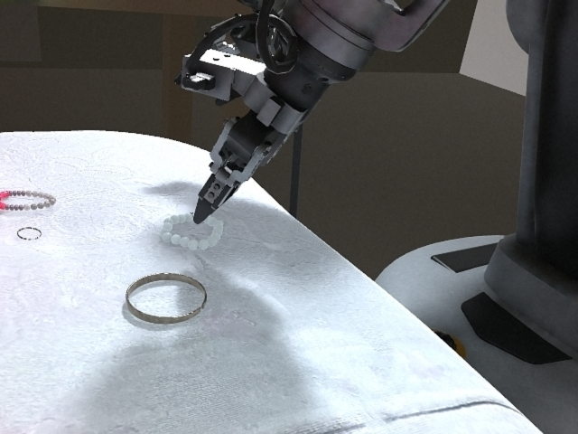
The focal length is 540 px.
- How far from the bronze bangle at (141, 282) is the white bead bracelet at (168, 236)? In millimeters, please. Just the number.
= 81
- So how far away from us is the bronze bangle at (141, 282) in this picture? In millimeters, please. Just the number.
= 456
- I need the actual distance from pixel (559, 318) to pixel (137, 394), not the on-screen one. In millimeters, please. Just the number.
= 592
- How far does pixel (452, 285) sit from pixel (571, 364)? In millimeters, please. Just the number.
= 199
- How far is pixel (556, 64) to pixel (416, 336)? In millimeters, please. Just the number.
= 362
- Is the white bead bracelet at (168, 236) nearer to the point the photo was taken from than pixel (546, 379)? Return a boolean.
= true
